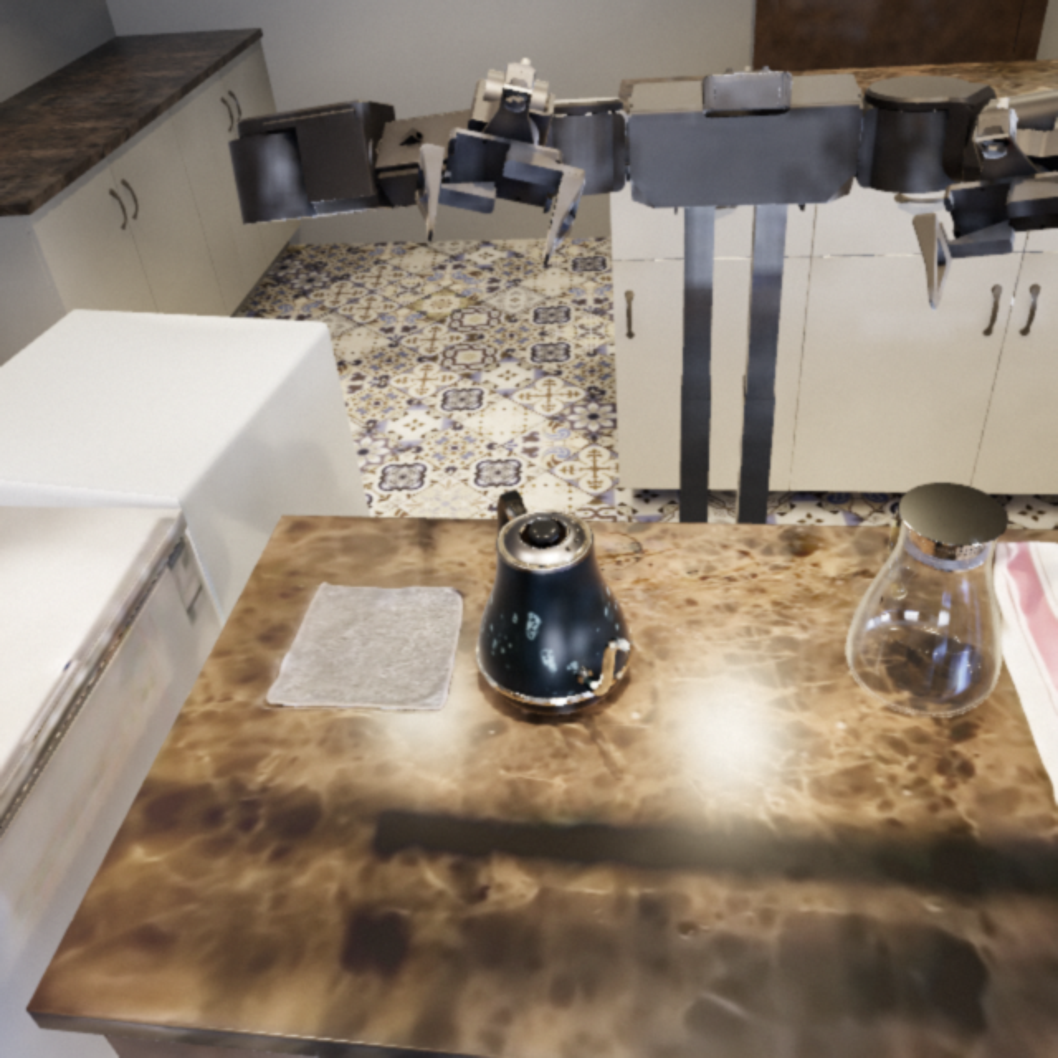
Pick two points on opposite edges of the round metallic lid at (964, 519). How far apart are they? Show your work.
Real size: about 9.0 cm
Endpoints: (899, 501), (1004, 531)
Size in the image = sqrt((1004 - 899)^2 + (531 - 501)^2) = 109 px
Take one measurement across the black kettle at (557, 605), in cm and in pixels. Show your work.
Real size: about 13.8 cm
Endpoints: (489, 595), (626, 616)
Size in the image = sqrt((626 - 489)^2 + (616 - 595)^2) = 139 px
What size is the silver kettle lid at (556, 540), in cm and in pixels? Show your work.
Real size: about 7.9 cm
Endpoints: (502, 540), (586, 540)
Size in the image = 586 - 502 = 84 px
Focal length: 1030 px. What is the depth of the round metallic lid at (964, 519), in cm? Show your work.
Distance from the camera = focal length * real size / size in the image = 1030 * 9.0 / 109 = 85.0 cm
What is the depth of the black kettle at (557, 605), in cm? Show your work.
Distance from the camera = focal length * real size / size in the image = 1030 * 13.8 / 139 = 102.3 cm
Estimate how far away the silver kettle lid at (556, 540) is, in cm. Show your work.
Distance from the camera = focal length * real size / size in the image = 1030 * 7.9 / 84 = 96.9 cm
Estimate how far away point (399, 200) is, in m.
1.078
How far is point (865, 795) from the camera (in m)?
0.916
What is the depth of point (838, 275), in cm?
234.1
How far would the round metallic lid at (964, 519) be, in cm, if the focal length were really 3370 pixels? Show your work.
Distance from the camera = focal length * real size / size in the image = 3370 * 9.0 / 109 = 278.3 cm
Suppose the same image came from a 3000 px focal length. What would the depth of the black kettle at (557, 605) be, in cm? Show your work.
Distance from the camera = focal length * real size / size in the image = 3000 * 13.8 / 139 = 297.8 cm
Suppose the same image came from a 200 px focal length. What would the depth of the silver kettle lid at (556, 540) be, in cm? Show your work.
Distance from the camera = focal length * real size / size in the image = 200 * 7.9 / 84 = 18.8 cm
